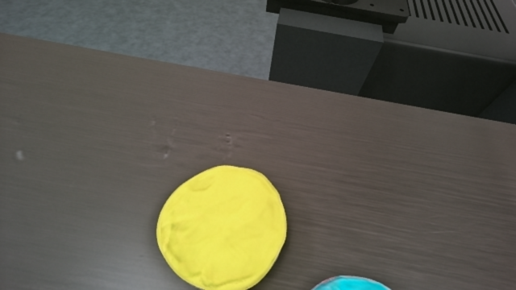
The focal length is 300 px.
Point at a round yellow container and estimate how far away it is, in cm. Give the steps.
Position in the image: (211, 250)
Endpoints: (157, 227), (286, 227)
Size in the image = 286 - 157 = 129 px
True size ≈ 9.0 cm
Distance from the camera = focal length × true size / size in the image = 300 × 9.0 / 129 = 20.9 cm
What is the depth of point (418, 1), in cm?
63.3
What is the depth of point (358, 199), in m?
0.257
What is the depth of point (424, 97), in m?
0.634
